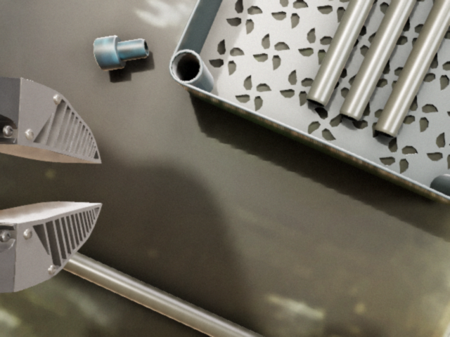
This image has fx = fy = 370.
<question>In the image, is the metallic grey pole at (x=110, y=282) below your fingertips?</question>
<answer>Yes.</answer>
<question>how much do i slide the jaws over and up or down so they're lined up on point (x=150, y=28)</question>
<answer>Just 1.7 cm right and 10.2 cm up.</answer>
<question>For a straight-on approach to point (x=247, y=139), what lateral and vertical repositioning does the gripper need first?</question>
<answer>It needs 8.0 cm right and 2.8 cm up.</answer>
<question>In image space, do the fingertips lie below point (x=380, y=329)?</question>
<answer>No.</answer>
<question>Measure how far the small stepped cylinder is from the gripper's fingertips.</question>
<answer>Something like 9.4 cm.</answer>
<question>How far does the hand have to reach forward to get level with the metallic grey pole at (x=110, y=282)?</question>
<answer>That'd be 6.4 cm.</answer>
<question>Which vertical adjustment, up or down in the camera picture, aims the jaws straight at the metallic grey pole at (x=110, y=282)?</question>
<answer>Nudge it down.</answer>
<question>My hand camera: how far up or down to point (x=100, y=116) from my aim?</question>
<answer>4.5 cm up in the tool frame.</answer>
